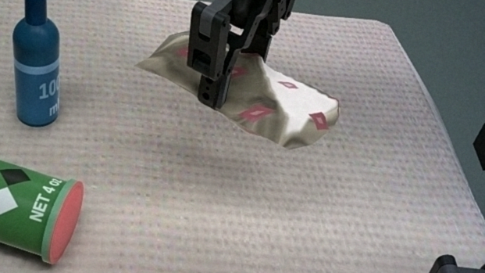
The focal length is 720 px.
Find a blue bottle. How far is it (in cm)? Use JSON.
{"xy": [29, 55], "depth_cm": 65.4}
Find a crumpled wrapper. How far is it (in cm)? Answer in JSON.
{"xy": [265, 95], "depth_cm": 57.5}
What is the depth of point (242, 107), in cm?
56.8
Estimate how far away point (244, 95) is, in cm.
57.3
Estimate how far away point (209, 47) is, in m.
0.505
